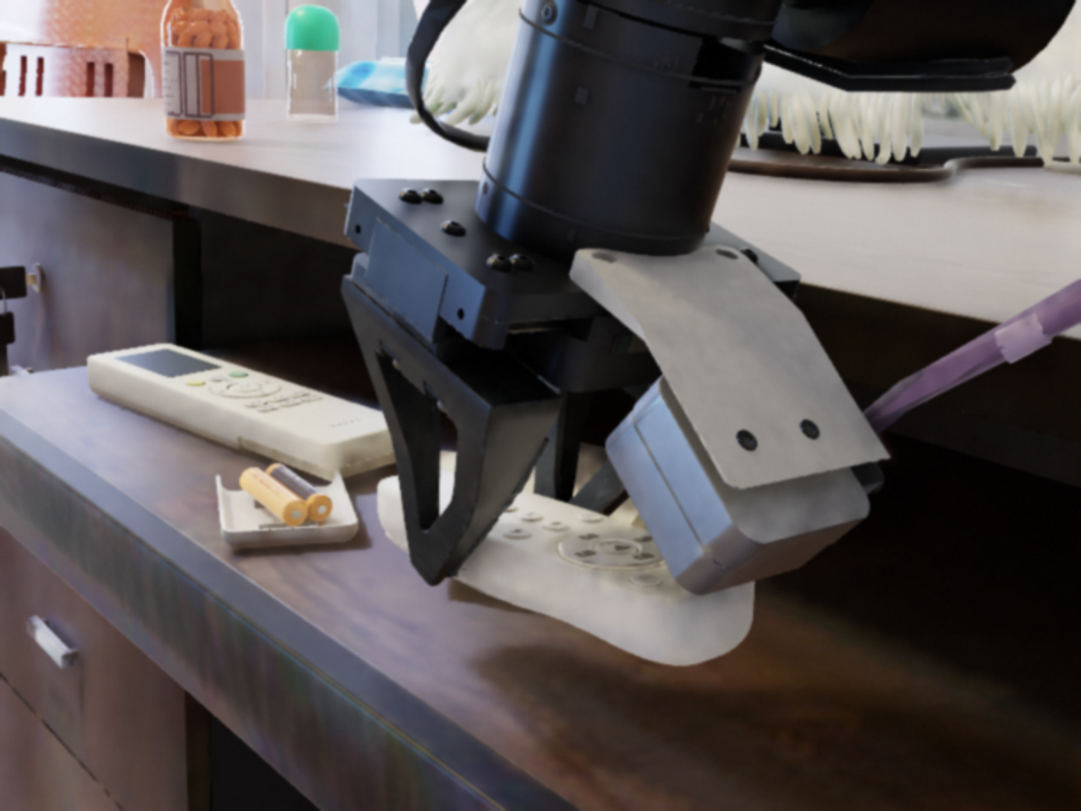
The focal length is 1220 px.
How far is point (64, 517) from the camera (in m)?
0.50
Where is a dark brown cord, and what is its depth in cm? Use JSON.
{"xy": [1002, 161], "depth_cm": 79.4}
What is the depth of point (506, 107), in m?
0.28
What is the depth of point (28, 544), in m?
0.54
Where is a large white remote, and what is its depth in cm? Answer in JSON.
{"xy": [348, 448], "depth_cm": 51.6}
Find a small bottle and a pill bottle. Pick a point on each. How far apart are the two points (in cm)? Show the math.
Small bottle: at (313, 78), depth ≈ 89.7 cm
Pill bottle: at (189, 83), depth ≈ 69.8 cm
Difference in the image plane ≈ 6.6 cm
Depth difference = 89.7 - 69.8 = 19.9 cm
Distance = sqrt(difference in the image plane^2 + depth difference^2) = sqrt(6.6^2 + 19.9^2) = 21.0 cm
